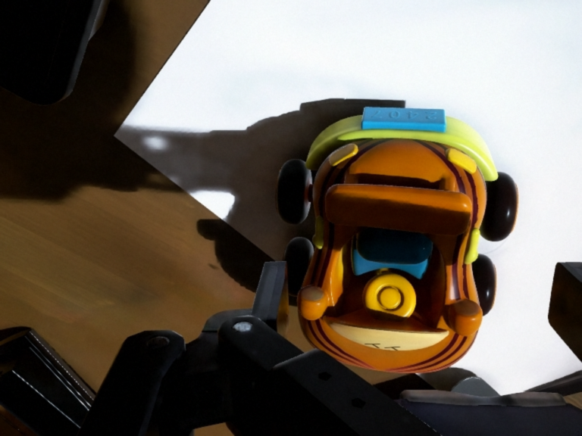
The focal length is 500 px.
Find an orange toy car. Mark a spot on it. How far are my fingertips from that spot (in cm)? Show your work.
Where the fingertips would meet: at (411, 273), depth ≈ 17.1 cm
Orange toy car: at (434, 190), depth ≈ 16.4 cm
Forward = object depth − fingertip depth = 16.4 − 17.1 = -0.7 cm
Right of the fingertips ≈ 0.6 cm
Down from the fingertips ≈ -2.8 cm
Distance = √(forward² + right² + down²) = √((-0.7)² + 0.6² + (-2.8)²) = 2.9 cm
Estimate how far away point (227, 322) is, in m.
0.118
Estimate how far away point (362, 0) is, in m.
0.191
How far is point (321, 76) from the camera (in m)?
0.210
